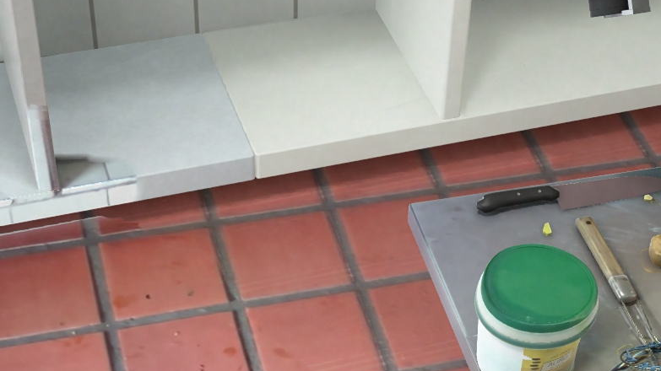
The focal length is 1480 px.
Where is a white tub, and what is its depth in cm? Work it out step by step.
Pixel: (538, 365)
Edges: (477, 330), (577, 349)
Span in pixels = √((577 - 477)² + (349 - 330)²) = 102 px
Real span ≈ 12.8 cm
Depth = focal length × real span / span in pixels = 1480 × 12.8 / 102 = 185.7 cm
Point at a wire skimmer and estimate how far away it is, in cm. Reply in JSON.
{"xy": [621, 293], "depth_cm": 203.5}
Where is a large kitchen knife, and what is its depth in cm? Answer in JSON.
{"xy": [592, 195], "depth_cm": 219.8}
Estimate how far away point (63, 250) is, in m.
3.300
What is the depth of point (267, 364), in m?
3.090
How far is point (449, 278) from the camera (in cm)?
205.6
